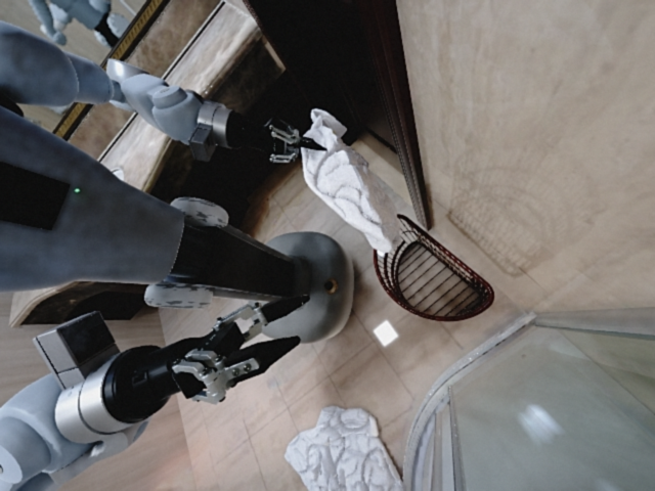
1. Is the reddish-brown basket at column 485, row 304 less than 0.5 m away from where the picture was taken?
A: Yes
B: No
B
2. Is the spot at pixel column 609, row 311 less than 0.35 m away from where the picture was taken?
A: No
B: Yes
A
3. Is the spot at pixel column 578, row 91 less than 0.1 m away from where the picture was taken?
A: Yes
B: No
B
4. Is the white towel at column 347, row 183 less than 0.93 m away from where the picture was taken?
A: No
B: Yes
B
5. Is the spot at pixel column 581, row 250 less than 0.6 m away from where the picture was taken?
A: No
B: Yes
B
